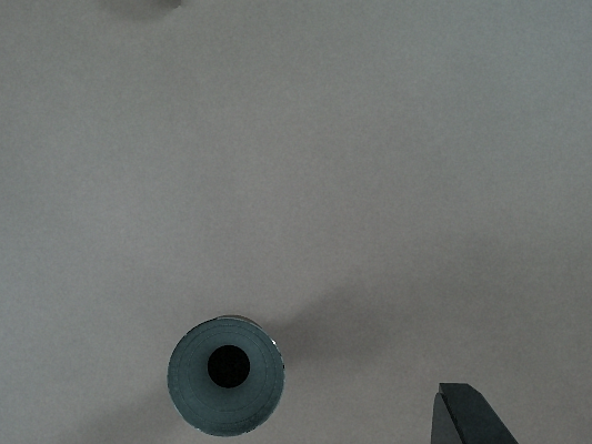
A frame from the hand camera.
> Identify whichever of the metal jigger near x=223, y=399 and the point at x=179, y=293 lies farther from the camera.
the point at x=179, y=293
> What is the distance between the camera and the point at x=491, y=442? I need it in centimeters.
The point at x=491, y=442 sits about 12.6 cm away.
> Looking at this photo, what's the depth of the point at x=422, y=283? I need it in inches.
Somewhere near 17.4 in.
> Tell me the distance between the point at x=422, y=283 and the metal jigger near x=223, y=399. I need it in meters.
That's roughly 0.143 m.
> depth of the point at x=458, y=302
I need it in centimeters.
Maybe 44.1 cm.
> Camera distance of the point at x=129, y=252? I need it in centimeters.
Its depth is about 43.2 cm.
